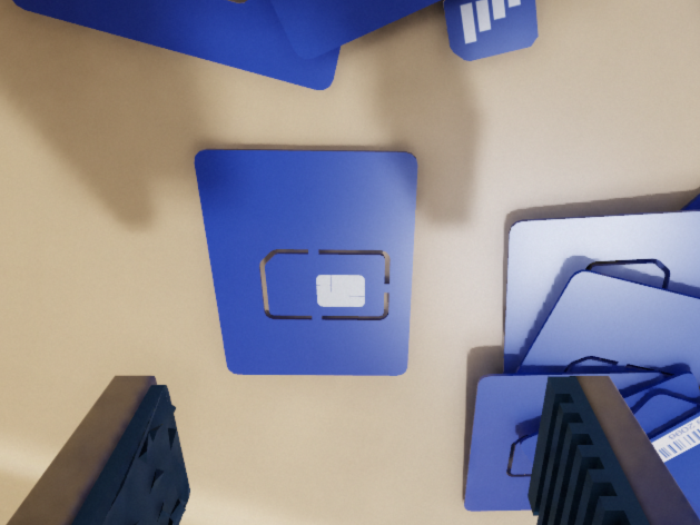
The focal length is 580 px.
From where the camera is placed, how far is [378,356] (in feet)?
0.447

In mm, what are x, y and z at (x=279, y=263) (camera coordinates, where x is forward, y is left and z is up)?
(125, 15, 0)

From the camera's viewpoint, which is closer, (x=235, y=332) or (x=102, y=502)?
(x=102, y=502)

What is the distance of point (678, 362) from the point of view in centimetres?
12.9

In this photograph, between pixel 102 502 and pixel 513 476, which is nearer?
pixel 102 502

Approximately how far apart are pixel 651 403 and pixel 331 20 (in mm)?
108

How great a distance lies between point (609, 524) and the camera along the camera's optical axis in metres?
0.059

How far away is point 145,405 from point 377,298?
0.061m

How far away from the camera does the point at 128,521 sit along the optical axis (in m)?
0.069

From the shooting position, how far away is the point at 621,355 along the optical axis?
0.422 feet

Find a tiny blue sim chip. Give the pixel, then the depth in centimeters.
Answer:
[496,3], 9.9 centimeters

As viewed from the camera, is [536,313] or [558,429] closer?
[558,429]

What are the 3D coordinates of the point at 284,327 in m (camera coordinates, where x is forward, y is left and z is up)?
(0.133, 0.015, -0.015)

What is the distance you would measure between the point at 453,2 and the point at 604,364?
8.5cm

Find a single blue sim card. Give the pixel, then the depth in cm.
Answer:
(274, 206), 11.9 cm

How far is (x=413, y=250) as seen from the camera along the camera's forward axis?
122mm

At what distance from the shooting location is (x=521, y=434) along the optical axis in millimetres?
142

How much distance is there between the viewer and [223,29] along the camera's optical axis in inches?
4.08
